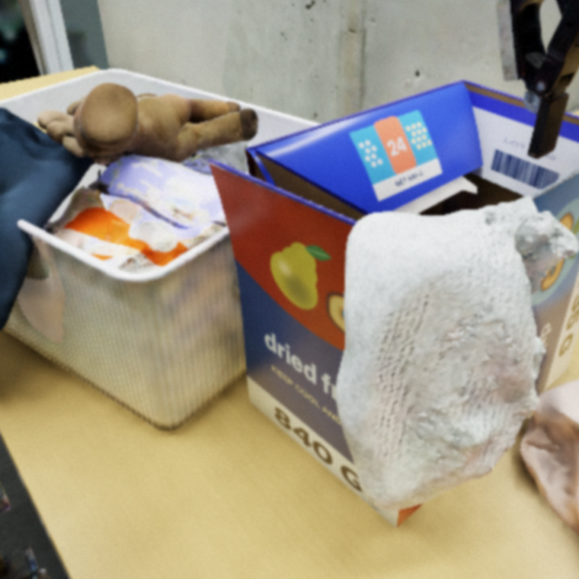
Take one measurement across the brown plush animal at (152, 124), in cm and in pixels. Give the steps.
Physical size ≈ 19.1 cm
Edge pixels: (37, 124), (258, 124)
Size in the image = 258 − 37 = 221 px
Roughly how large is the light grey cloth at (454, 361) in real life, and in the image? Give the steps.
Physical size ≈ 15.7 cm
Edge pixels: (445, 491), (466, 209)
Size in the image = √((466 − 445)² + (491 − 209)²) = 283 px
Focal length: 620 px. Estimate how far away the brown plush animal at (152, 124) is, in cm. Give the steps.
Depth = focal length × physical size ÷ size in the image = 620 × 19.1 ÷ 221 = 53.6 cm
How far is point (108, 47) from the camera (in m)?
1.261
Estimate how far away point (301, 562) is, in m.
0.413
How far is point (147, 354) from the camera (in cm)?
45.2
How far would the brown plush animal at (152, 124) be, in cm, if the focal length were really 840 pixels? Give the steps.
Depth = focal length × physical size ÷ size in the image = 840 × 19.1 ÷ 221 = 72.6 cm
